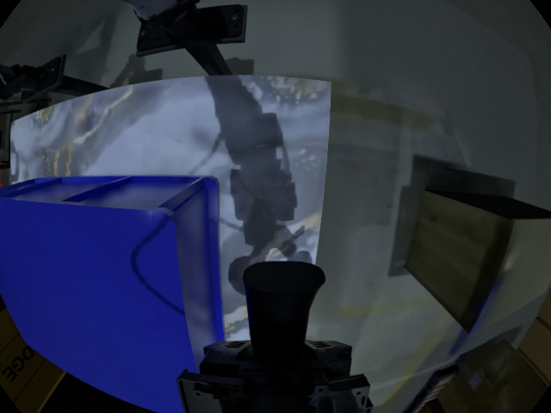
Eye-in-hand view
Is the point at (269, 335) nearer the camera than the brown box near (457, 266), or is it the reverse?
the point at (269, 335)
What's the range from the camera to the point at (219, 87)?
0.331 m
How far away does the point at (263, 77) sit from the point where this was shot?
0.328 m
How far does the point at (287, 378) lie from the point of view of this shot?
0.088 m
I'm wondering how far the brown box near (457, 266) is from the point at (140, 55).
1.344 m
